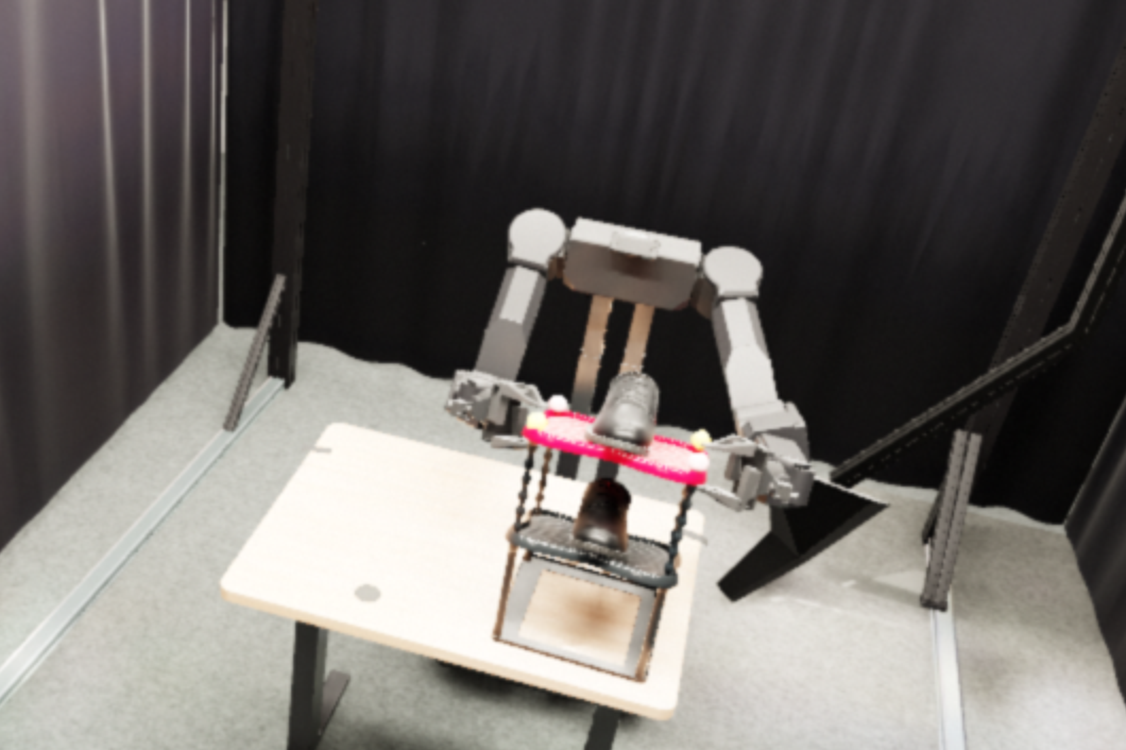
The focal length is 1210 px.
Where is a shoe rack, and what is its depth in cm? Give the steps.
Location: (644, 570)
Edge pixels: (516, 518), (681, 560)
Size in the image = √((681 - 516)² + (560 - 518)²) = 170 px
Real size ≈ 29.6 cm
Depth = focal length × real size / size in the image = 1210 × 29.6 / 170 = 210.7 cm
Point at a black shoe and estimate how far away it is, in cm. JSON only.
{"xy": [598, 525], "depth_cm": 191.7}
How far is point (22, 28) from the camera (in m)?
2.609
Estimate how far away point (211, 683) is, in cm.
284.7
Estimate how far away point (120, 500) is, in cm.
340.1
